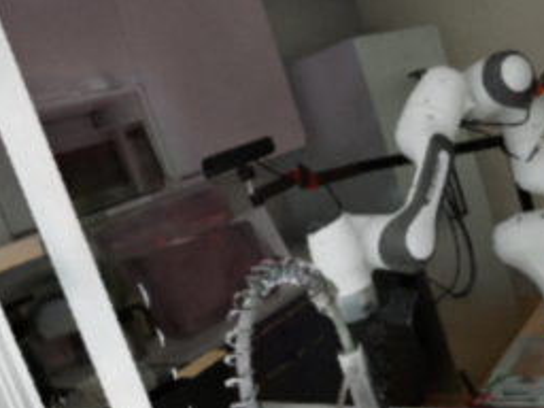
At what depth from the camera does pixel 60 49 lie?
2.28 metres

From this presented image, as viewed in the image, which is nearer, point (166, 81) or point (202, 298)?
point (202, 298)

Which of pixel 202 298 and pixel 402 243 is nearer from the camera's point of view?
pixel 402 243

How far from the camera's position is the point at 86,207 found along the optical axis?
225.1 cm

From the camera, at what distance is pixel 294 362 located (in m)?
2.42

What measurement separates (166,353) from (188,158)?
80.8 cm

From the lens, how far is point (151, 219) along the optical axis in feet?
8.19

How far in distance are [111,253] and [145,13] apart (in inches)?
37.42

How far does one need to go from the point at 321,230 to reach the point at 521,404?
643 mm

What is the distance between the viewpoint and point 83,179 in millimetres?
2263

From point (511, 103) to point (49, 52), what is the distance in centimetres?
165.5

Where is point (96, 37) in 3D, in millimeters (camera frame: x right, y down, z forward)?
(-628, -602, 2388)

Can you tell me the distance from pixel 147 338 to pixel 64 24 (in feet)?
3.80

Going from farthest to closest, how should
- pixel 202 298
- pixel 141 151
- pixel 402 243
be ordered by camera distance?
pixel 141 151
pixel 202 298
pixel 402 243

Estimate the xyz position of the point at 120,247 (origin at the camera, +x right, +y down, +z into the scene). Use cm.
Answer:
(-54.9, 16.1, 238.2)

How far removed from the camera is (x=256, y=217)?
263.0 centimetres

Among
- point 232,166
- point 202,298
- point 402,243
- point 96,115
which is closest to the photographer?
point 402,243

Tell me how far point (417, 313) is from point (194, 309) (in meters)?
1.26

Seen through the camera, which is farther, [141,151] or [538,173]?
[141,151]

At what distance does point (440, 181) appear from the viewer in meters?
1.07

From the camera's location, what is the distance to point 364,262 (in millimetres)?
1081

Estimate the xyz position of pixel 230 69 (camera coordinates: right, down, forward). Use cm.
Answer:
(-17.6, -59.0, 283.1)

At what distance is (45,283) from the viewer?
7.811ft
